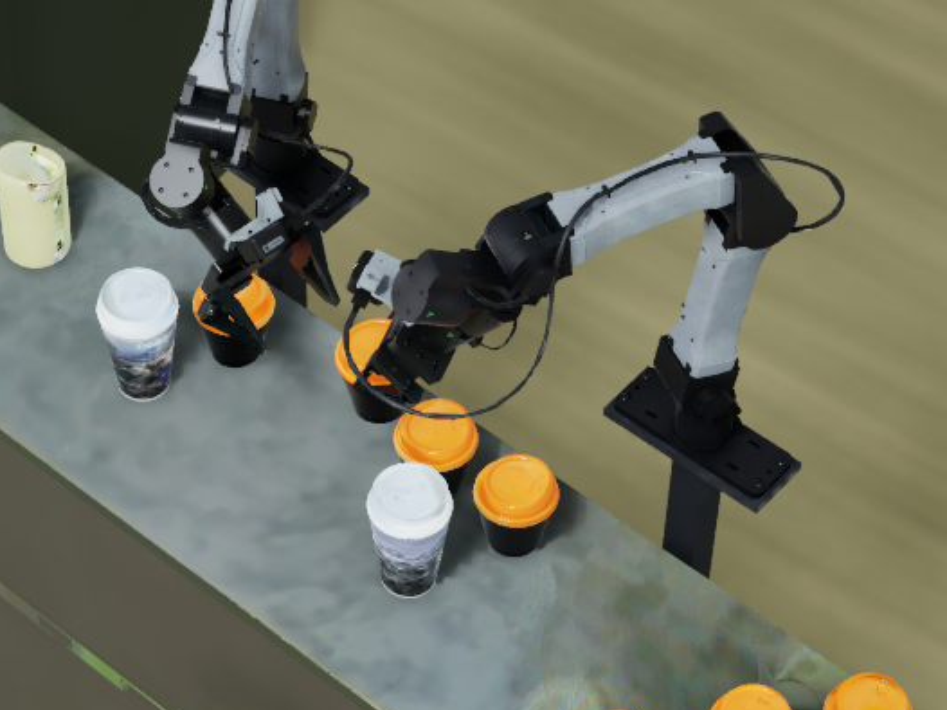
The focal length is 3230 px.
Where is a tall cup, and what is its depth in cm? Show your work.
Location: (402, 557)
Endpoints: (378, 559), (439, 560)
Size in the image = √((439 - 378)² + (560 - 559)²) = 61 px
Physical size ≈ 6.3 cm
Distance = focal length × physical size / size in the image = 3230 × 6.3 / 61 = 333.6 cm
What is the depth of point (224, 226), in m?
3.364
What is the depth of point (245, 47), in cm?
338.5
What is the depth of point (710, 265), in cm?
328.3
